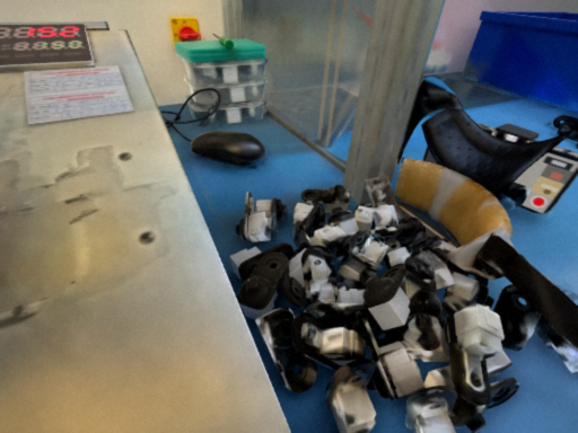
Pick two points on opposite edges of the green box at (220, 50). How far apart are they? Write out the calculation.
Real size ≈ 14.5 cm
Edge pixels: (176, 53), (265, 48)
Apparent size = √((265 − 176)² + (53 − 48)²) = 89 px
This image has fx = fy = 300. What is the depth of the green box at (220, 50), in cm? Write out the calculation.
Distance = focal length × real size / apparent size = 300 × 14.5 / 89 = 48.9 cm
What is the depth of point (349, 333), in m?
0.195
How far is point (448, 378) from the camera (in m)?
0.185
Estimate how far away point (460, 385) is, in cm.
16.8
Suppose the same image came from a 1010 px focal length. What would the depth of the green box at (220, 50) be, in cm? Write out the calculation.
Distance = focal length × real size / apparent size = 1010 × 14.5 / 89 = 164.6 cm
